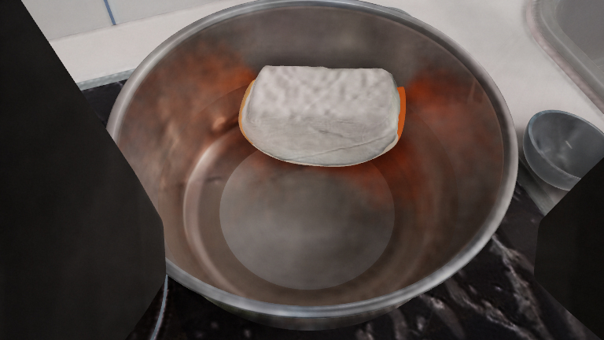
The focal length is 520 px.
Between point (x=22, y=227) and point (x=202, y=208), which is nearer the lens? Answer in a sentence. It's point (x=22, y=227).
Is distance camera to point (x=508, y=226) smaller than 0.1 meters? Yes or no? no
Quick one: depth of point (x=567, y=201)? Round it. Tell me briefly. About 0.09 meters.
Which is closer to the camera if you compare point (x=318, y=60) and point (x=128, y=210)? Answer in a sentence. I'd say point (x=128, y=210).
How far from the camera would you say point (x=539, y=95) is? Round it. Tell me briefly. About 0.23 meters from the camera.
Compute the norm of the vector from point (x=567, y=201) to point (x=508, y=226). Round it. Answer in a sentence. I'd say 0.11 meters.
